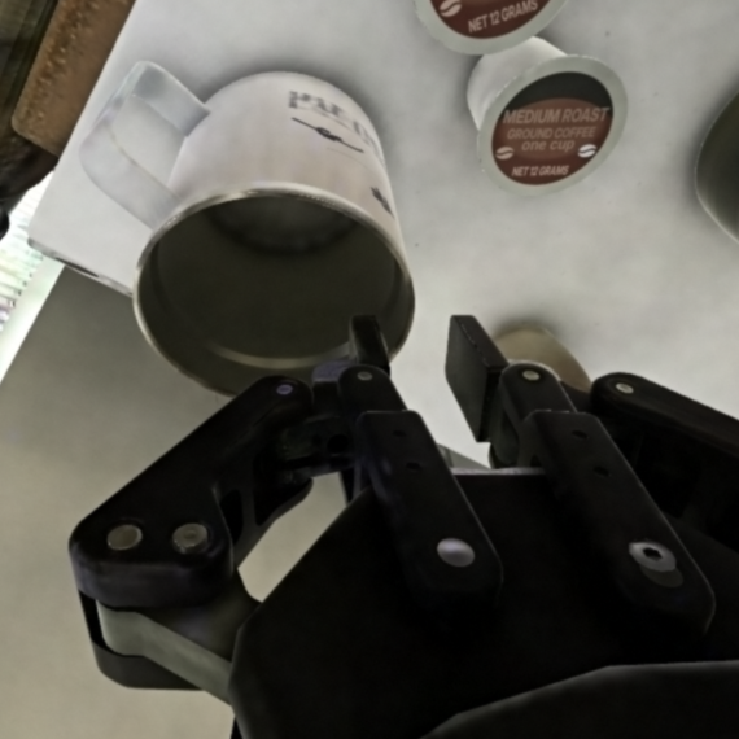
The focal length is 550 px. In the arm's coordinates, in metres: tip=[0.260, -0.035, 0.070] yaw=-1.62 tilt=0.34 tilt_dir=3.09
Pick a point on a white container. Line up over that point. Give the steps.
White container: pixel (226, 294)
Spot straight below the gripper: (398, 292)
Gap right in the image: about -0.066 m
Gap up in the image: about -0.028 m
Image right, in the arm's axes = (cos(yaw), sin(yaw)) = (cos(-1.62), sin(-1.62)) = (-0.049, -0.999)
Image up, in the arm's axes = (-sin(yaw), cos(yaw)) = (0.999, -0.049)
Move = gap right * image right + gap up * image up = -0.066 * (-0.049, -0.999) + (-0.028) * (0.999, -0.049) = (-0.025, 0.067) m
Goal = tip + move = (0.260, -0.035) + (-0.025, 0.067) = (0.235, 0.032) m
Distance to move = sqrt((-0.025)^2 + 0.067^2) = 0.072 m
Already lined up (within 0.02 m)? 0.072 >= 0.02, so no
